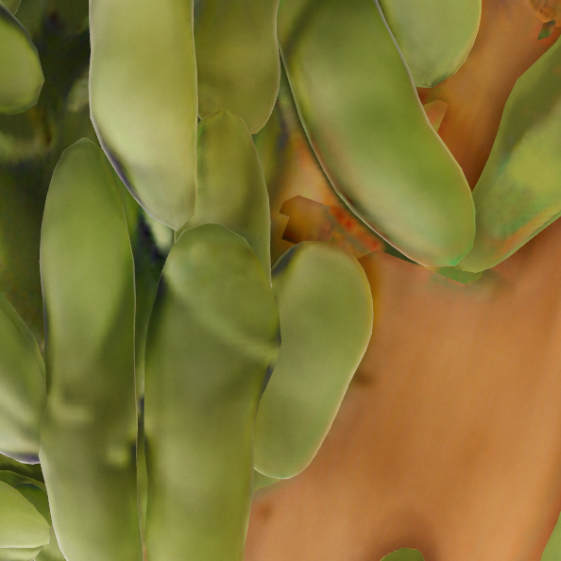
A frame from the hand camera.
**Question:** Depth of the surface at (541, 166) from the viewer?
**Answer:** Roughly 5.9 cm.

**Question:** How much distance separates the camera from the surface at (375, 200)?
**Answer:** Roughly 6.0 cm.

**Question:** What distance is the surface at (122, 268) from the camera at?
**Answer:** Roughly 5.2 cm.

**Question:** Quick sanity check: the surface at (348, 195) more than 10 cm out from the camera? (Y/N)
**Answer:** N.

**Question:** Measure the straight-line distance from the surface at (237, 385) to the surface at (122, 268).
**Answer:** Roughly 1.7 cm.

